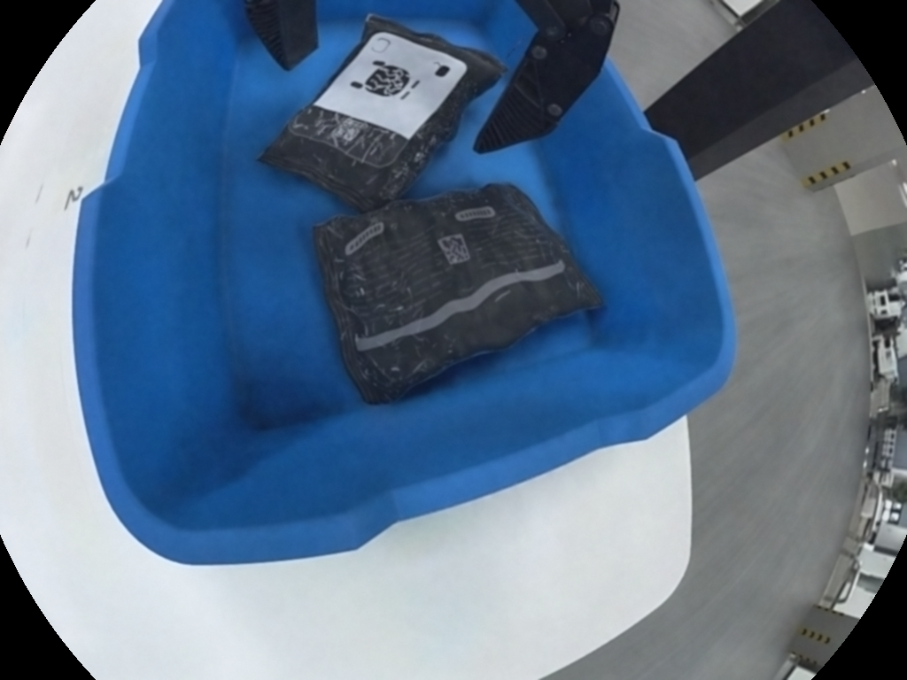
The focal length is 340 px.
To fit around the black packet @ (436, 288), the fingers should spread seven centimetres.
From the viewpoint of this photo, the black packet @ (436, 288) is thirteen centimetres away.
